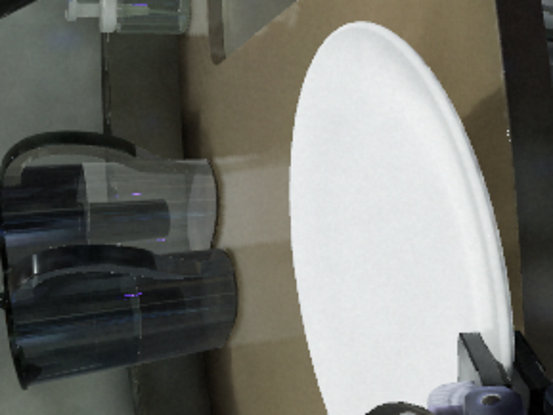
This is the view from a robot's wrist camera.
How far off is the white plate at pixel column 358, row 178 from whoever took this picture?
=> ~25.2cm.
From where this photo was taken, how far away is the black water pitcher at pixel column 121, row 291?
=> ~63.6cm.
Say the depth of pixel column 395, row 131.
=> ~21.0cm.
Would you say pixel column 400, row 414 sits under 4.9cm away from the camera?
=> No.
